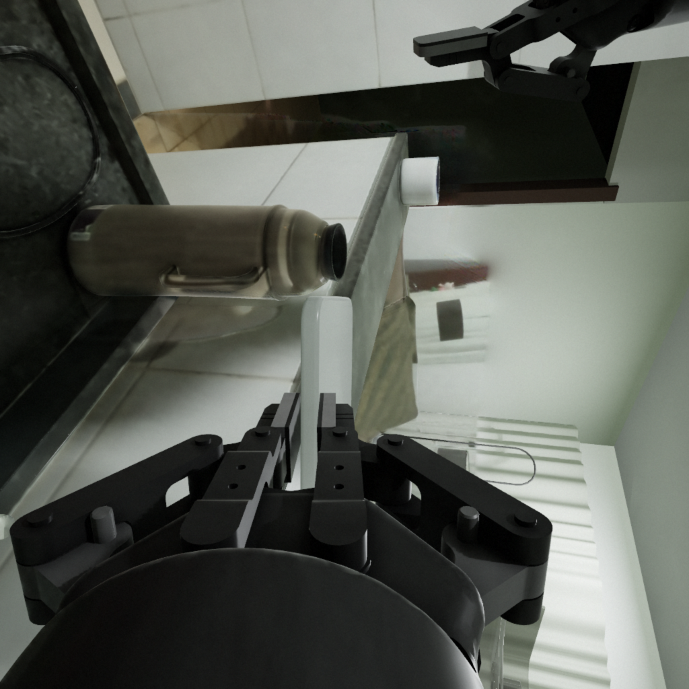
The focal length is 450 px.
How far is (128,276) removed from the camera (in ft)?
1.582

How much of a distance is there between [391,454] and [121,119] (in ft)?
1.880

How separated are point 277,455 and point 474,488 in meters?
0.061

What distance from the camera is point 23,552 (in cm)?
10.1

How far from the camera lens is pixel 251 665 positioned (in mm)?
45

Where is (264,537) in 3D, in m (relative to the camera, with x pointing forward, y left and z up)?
(0.102, 0.018, -0.044)

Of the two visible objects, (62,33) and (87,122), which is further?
(87,122)

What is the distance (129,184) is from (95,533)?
0.579 m

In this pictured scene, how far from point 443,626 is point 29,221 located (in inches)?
20.93

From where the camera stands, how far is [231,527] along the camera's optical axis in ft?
0.303

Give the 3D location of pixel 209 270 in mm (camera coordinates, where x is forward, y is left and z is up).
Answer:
(452, 136, 74)

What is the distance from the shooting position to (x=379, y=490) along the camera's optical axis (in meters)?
0.144

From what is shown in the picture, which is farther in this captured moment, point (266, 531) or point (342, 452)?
point (342, 452)

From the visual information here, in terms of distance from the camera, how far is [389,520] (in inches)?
4.26

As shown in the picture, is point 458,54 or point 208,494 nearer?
point 208,494

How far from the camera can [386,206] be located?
0.698 m

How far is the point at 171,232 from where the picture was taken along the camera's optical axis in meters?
0.455
